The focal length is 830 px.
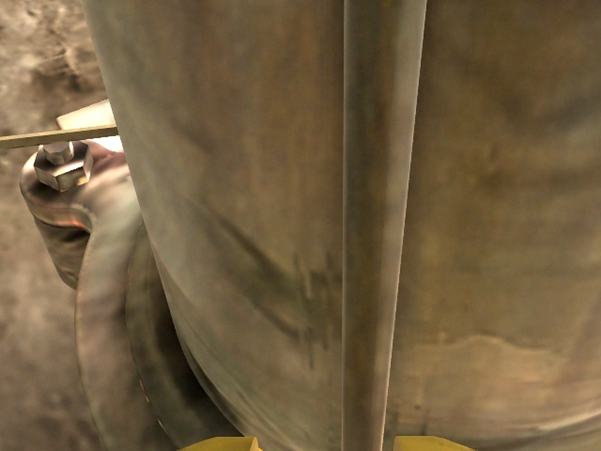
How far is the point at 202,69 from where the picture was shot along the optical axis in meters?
0.078

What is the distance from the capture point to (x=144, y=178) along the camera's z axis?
11.0 cm

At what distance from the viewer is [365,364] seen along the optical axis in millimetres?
87

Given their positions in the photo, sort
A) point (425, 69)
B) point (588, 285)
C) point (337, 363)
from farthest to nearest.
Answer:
point (337, 363) → point (588, 285) → point (425, 69)

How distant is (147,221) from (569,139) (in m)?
0.072

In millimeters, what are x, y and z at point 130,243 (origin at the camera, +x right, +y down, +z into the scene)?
(-37, 4, 182)

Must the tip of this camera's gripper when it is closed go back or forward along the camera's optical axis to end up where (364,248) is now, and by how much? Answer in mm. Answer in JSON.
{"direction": "back", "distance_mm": 23}

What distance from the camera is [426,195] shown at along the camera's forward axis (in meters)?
0.077

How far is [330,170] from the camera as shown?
7.9 centimetres

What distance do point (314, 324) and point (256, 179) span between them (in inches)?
0.96

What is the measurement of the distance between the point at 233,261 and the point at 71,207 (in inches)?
3.86

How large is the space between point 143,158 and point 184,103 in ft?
0.074

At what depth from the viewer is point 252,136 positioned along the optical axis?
8.1cm

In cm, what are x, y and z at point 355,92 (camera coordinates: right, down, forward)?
(0.4, -0.9, 5.8)

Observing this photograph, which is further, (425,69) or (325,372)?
(325,372)

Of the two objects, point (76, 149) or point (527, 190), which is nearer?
point (527, 190)

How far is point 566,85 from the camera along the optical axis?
0.211 feet

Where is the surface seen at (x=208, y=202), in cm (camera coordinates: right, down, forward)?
(-1.1, -0.3, 9.6)

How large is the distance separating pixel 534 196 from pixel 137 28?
0.042m

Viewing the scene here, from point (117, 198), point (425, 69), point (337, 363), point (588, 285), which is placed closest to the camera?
point (425, 69)

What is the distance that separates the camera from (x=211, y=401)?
0.502 feet

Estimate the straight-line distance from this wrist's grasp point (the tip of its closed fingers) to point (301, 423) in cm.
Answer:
3.3

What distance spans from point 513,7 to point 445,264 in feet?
0.105

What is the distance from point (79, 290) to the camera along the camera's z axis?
0.573ft

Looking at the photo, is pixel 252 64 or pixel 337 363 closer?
pixel 252 64

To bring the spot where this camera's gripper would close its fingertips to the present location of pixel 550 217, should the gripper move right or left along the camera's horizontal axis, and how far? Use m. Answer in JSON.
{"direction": "right", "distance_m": 0.020}

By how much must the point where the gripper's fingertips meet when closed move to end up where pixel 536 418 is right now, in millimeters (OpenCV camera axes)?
(29, -2, 17)
